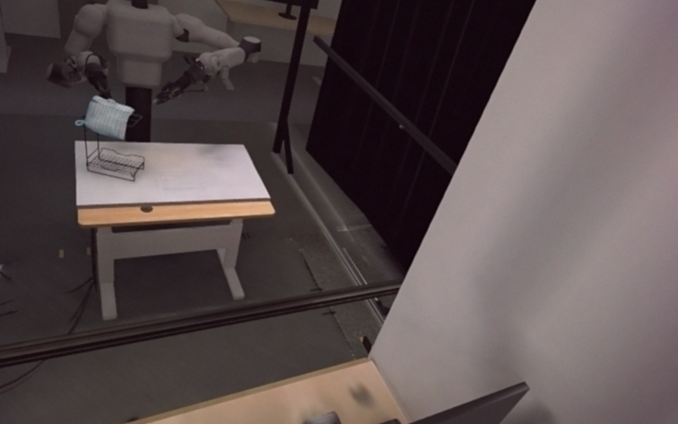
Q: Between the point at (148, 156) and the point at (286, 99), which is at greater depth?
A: the point at (286, 99)
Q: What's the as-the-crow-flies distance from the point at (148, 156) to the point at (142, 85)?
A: 0.42 m
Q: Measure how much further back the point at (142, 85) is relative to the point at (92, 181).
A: 0.40 m
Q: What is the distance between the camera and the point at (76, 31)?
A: 2.04 m
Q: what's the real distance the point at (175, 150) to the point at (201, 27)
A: 0.62 m
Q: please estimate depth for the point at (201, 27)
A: 2.21 m
